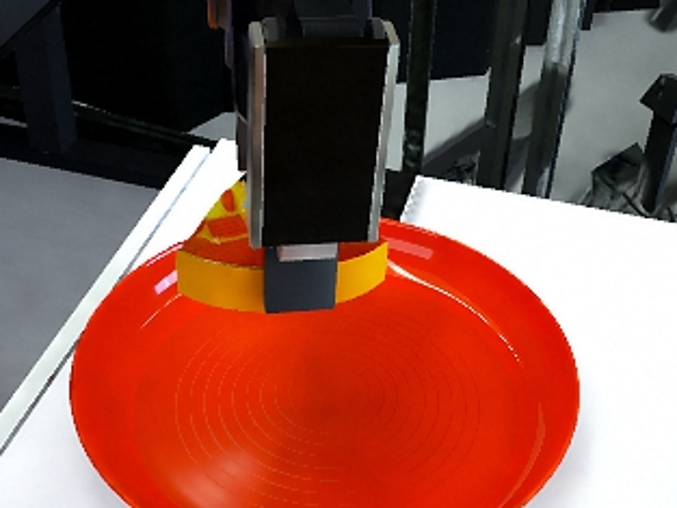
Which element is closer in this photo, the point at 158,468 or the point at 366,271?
the point at 366,271

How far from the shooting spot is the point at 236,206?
13.47 inches

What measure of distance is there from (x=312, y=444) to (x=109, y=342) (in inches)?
3.50

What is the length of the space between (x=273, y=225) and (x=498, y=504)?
0.15 meters

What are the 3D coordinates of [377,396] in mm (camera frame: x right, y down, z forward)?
(15, 54, 404)

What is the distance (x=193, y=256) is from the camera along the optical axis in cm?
32.2

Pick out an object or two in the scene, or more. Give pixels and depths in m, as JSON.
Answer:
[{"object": "red plate", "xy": [243, 424], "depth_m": 0.392}]

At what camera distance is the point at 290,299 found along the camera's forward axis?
319mm

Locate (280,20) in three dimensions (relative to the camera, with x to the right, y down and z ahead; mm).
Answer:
(-14, -57, 265)

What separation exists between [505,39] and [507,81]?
0.211ft

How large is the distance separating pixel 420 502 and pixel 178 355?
0.12m

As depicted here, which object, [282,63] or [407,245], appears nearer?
[282,63]

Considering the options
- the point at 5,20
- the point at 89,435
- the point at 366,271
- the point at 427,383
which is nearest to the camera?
the point at 366,271

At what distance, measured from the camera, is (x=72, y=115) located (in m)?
1.98

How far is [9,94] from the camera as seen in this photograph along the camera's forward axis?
6.955 feet

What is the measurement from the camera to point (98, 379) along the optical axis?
15.75 inches

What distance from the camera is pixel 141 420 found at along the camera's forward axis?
0.40 meters

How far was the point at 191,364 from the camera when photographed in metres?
0.42
